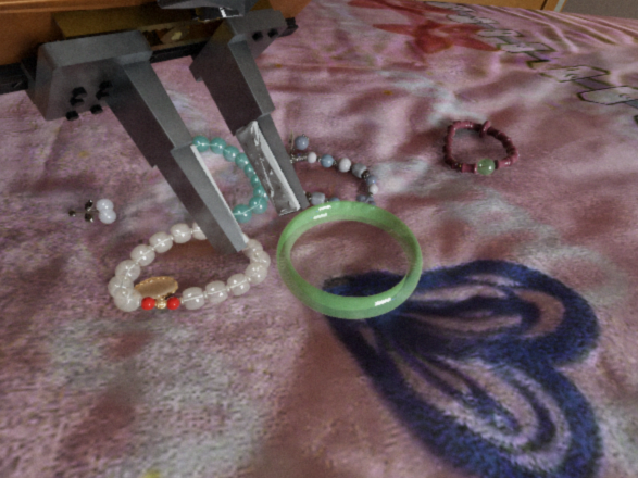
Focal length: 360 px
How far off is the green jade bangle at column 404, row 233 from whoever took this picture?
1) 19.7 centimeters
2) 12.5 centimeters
1
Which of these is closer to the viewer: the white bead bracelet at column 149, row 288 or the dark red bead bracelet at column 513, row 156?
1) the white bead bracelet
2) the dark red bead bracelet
1
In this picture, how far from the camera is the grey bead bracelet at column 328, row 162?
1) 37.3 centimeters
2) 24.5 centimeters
2
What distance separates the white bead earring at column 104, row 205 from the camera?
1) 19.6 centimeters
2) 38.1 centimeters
1
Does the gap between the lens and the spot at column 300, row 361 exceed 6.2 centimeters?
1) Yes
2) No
1
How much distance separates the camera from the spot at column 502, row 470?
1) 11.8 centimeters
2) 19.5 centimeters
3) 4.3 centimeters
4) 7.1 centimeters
1
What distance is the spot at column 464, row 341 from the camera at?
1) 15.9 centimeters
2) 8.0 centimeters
1
